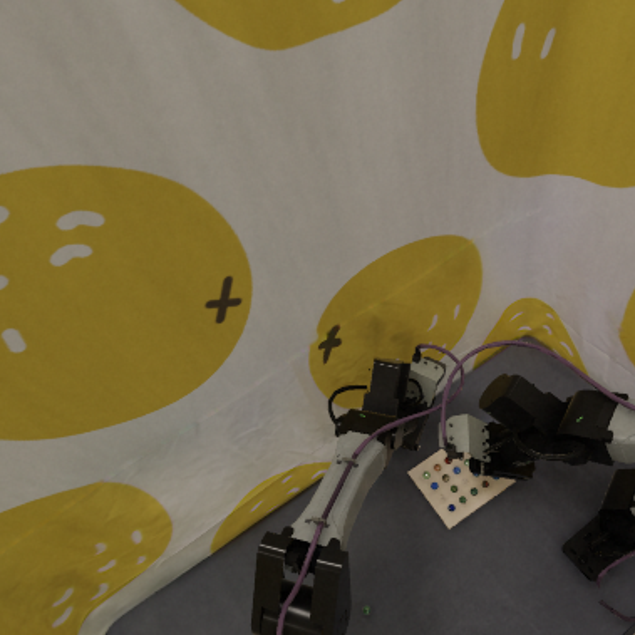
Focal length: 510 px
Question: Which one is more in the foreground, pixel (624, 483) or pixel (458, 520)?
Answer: pixel (624, 483)

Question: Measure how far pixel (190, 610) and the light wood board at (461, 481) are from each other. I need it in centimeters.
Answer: 51.3

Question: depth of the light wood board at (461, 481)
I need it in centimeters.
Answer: 83.3

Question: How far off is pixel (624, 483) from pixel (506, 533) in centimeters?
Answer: 22.1

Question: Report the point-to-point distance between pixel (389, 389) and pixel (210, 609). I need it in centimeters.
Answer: 49.4

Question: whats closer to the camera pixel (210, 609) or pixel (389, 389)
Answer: pixel (389, 389)

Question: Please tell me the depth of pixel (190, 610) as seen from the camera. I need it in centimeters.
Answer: 82.1

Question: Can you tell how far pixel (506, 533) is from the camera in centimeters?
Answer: 76.7

